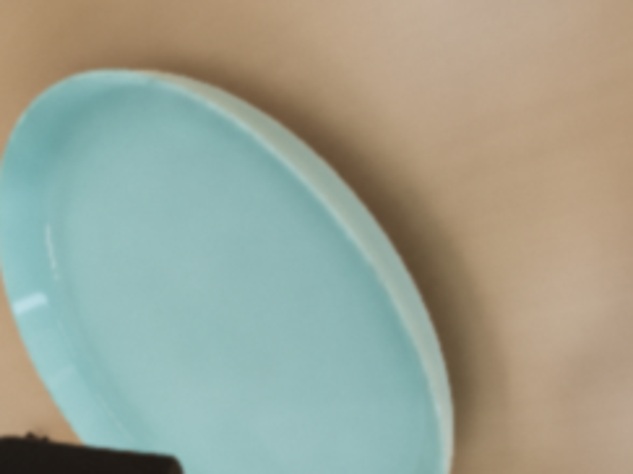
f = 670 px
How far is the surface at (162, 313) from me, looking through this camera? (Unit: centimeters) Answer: 22.4cm
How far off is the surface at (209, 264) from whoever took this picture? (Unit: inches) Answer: 7.9in
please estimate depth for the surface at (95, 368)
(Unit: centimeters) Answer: 26.7cm
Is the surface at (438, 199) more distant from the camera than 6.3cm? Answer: yep
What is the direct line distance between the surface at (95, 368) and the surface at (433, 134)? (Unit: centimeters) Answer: 18.5cm
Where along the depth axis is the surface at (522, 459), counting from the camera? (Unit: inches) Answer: 6.7in
